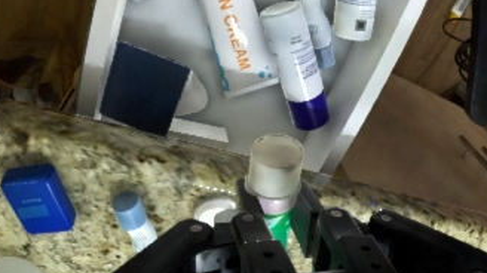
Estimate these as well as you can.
Along its own axes, the gripper should go toward the white cylindrical container at (352, 27) by 0.10 m right and 0.09 m up.
The approach depth from the fingertips to the sun cream container at (236, 71) is about 0.17 m.
Projected onto the approach axis, the distance from the fingertips to the white cylindrical container at (352, 27) comes to 0.14 m.
